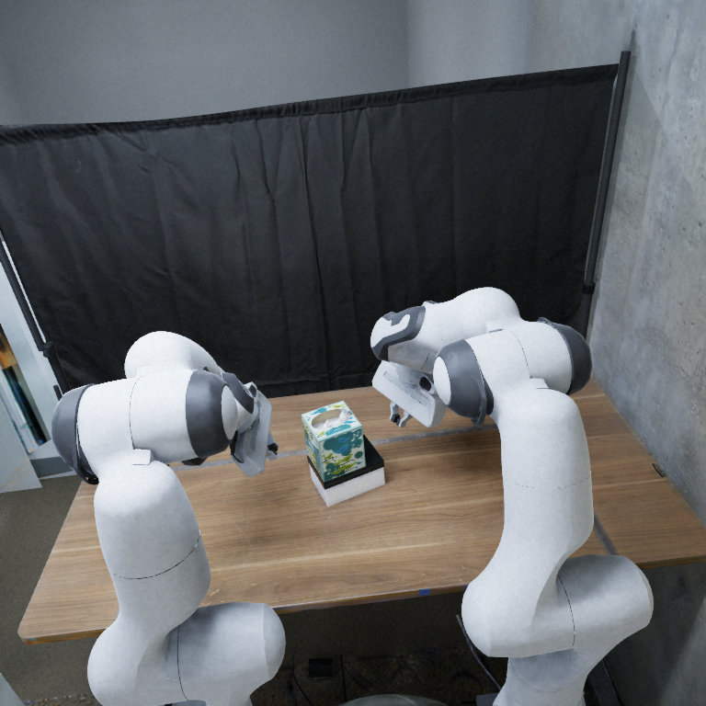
- Range to point (519, 240)? Reply in plain English.
- Point (519, 240) sits 1.65 m from the camera.
- i need the depth for the teal bird tissue box at (349, 454)
Reply in plain English.
- Relative to the camera, the teal bird tissue box at (349, 454) sits at a depth of 1.42 m.
- quick q: the black lid at (372, 465) under 0.7 m from the cam? Return a boolean.
- False
